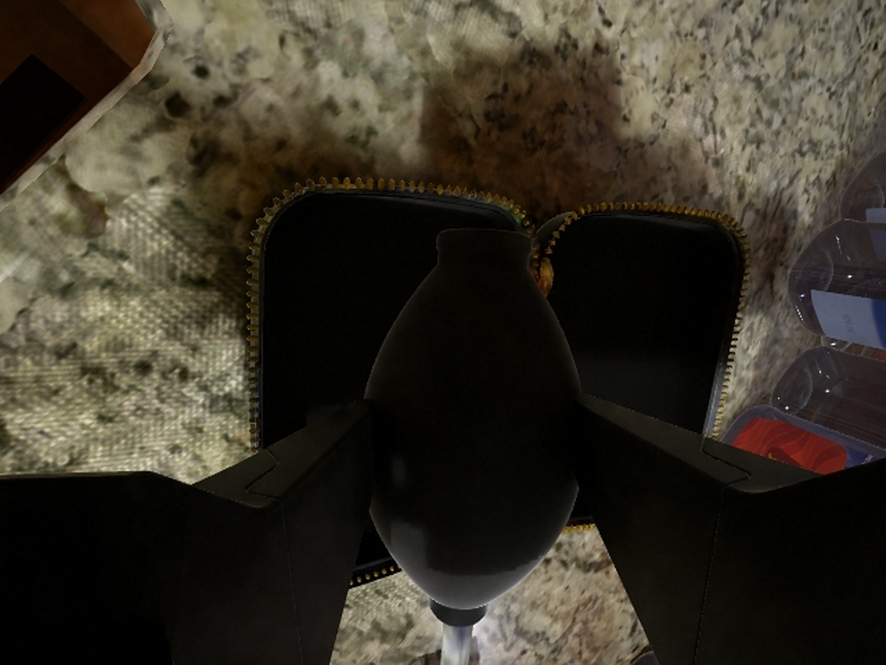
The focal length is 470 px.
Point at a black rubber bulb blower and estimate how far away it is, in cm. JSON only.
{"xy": [505, 378], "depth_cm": 9.1}
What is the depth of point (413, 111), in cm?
16.7
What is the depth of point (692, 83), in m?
0.220
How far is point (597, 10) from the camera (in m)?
0.189
